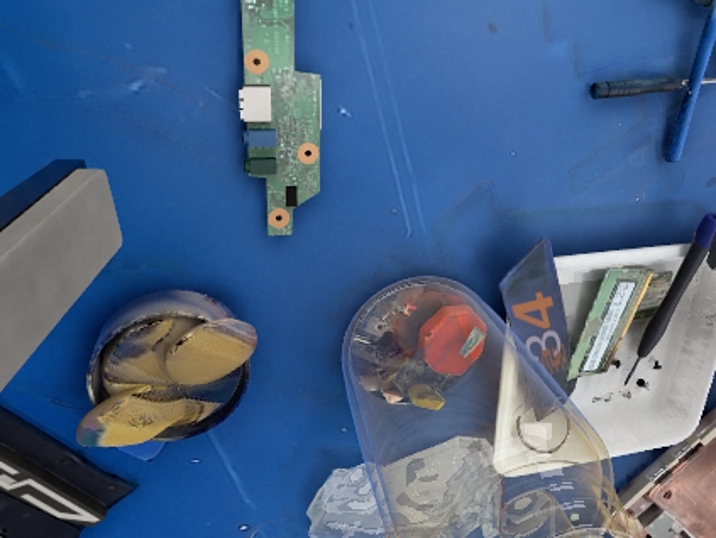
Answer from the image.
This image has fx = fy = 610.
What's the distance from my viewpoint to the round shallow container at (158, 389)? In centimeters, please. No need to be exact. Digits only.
25
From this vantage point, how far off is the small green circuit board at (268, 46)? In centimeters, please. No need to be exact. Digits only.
22
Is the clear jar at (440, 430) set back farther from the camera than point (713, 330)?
nope
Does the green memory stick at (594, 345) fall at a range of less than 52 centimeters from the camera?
yep
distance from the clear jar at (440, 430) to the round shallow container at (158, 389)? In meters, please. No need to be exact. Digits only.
0.12
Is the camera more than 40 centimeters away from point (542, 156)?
nope
